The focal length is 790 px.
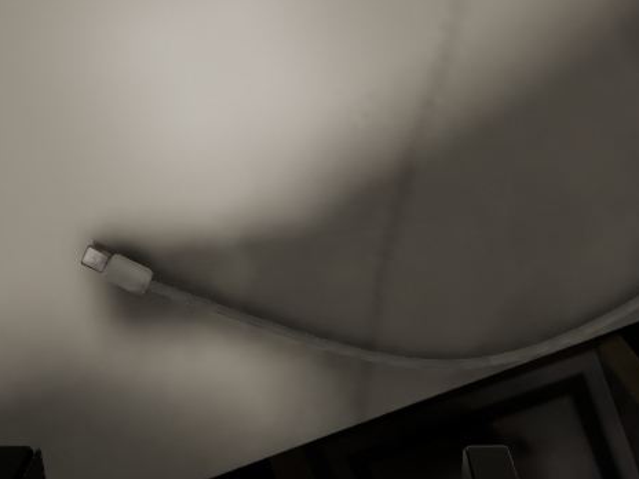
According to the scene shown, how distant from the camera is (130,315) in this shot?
236mm

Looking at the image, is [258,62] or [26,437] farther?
[26,437]

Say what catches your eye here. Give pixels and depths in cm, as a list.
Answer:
- thin charging cable (141, 278): 22.5 cm

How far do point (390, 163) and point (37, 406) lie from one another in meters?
0.131

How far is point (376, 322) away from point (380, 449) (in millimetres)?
1113

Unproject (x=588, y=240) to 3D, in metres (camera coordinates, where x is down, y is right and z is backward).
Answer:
(0.000, 0.077, -0.226)

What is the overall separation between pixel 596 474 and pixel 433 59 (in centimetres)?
125.3

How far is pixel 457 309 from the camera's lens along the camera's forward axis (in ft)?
0.766

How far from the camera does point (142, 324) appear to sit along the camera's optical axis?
0.236 m

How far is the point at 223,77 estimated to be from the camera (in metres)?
0.213

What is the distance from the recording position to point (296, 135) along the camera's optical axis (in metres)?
0.218

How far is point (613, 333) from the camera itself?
1.235 metres

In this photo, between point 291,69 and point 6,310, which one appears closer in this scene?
point 291,69

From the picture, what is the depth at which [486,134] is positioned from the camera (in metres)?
0.217

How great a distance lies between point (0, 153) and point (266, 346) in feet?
0.307

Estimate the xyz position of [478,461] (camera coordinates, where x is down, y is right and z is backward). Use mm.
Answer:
(37, 26, -134)

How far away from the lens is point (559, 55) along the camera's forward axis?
21.0 cm
